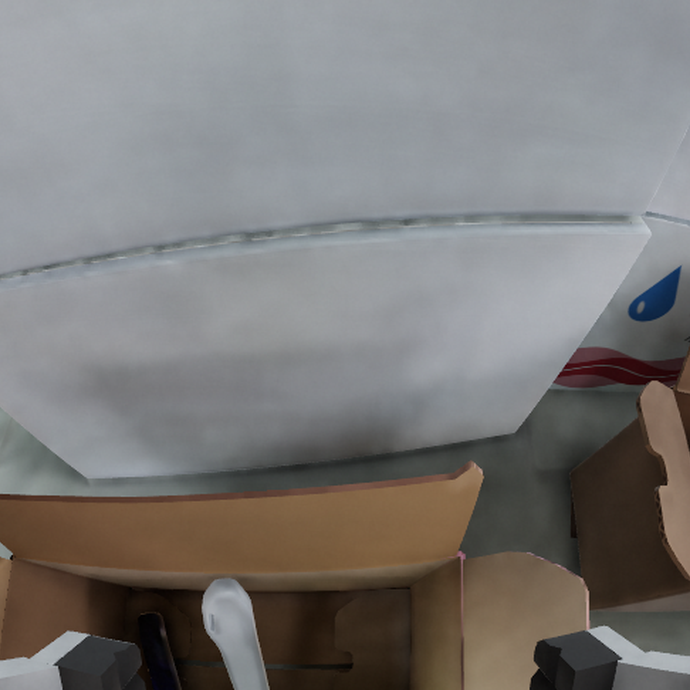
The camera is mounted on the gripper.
**Question:** What's the camera depth reading for the small purple cutter at pixel 165,683? (in millimeters) Digits only.
**Answer:** 239

**Question:** How far into the scene is the point at 78,132, counting from the camera? (in millimeters) Digits only.
**Answer:** 119

**Question:** Find the depth of the point at 85,10. (in millimeters) Digits only.
**Answer:** 89

**Question:** depth of the point at 318,436
(in millimeters) Digits only.
**Answer:** 306

